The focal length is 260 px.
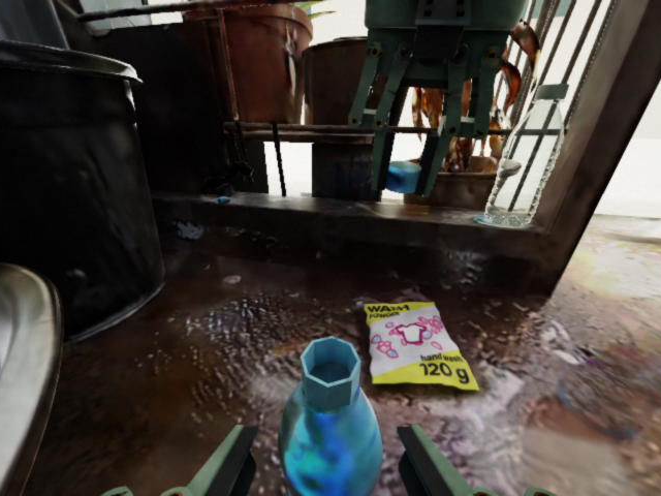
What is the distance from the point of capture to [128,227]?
1.113 feet

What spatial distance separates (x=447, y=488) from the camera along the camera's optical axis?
0.322 ft

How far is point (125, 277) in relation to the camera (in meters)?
0.349

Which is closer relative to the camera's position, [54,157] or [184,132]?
[54,157]

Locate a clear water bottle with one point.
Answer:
(520, 173)

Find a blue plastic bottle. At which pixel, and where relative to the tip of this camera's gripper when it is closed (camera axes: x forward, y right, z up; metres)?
(309, 435), offset (-0.037, -0.007, 0.026)

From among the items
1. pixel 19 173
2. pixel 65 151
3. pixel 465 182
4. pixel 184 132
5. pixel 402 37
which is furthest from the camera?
pixel 184 132

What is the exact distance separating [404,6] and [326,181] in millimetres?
351

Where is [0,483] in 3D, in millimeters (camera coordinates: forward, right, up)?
(79, -104, -74)

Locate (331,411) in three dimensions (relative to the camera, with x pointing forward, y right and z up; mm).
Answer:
(111, 0, -70)

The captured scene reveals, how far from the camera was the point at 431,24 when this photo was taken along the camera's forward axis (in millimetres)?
136

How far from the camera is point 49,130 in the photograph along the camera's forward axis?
239 mm

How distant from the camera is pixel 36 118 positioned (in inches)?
8.96

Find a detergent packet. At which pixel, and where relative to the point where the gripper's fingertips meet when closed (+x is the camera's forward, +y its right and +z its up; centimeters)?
(411, 342), offset (15.6, 9.7, -0.2)

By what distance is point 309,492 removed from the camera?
0.116 m

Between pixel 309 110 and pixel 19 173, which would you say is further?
pixel 309 110

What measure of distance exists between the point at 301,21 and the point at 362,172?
0.260 m

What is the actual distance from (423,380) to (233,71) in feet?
1.735

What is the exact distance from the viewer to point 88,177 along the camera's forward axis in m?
0.278

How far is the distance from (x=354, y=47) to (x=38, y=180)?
0.412 meters
